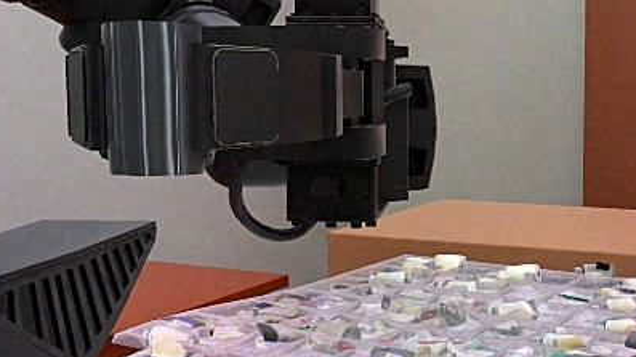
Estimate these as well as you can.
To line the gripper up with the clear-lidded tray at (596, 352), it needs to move 0.15 m right.
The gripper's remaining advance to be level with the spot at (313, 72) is 0.05 m.
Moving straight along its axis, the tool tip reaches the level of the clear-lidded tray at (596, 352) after 0.33 m.
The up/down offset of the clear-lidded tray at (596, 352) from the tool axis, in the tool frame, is 0.15 m down.
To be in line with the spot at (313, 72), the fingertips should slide 0.04 m right.
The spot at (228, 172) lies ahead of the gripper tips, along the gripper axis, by 0.31 m.
